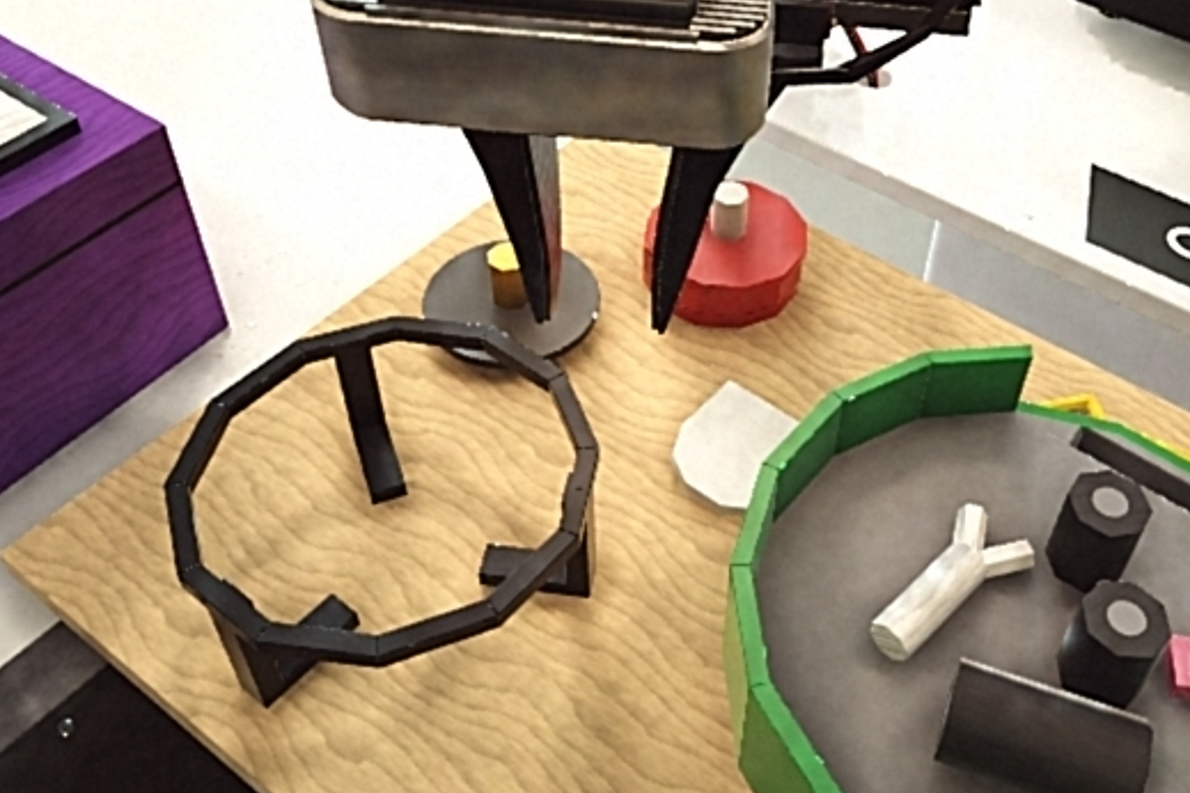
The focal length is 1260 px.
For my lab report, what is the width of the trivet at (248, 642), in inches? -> About 4.4 inches.
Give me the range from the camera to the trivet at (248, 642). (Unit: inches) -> About 12.1 inches.
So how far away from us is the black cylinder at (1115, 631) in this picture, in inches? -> About 11.5 inches.
